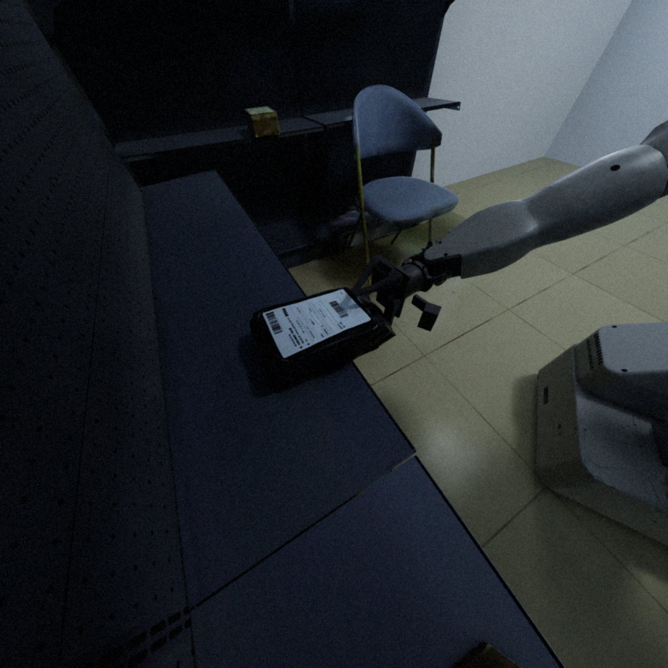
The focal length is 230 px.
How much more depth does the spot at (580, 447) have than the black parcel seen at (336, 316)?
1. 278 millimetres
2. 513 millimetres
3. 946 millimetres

1. 278 millimetres

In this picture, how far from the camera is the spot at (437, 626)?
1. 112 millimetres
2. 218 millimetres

2. 218 millimetres

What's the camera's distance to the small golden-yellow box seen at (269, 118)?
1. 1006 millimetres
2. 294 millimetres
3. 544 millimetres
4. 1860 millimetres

1. 1006 millimetres

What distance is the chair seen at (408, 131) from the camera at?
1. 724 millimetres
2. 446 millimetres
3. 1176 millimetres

3. 1176 millimetres

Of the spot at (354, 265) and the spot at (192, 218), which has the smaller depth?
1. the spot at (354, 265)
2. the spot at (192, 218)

2. the spot at (192, 218)

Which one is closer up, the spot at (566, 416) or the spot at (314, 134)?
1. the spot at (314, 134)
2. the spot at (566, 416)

2. the spot at (566, 416)

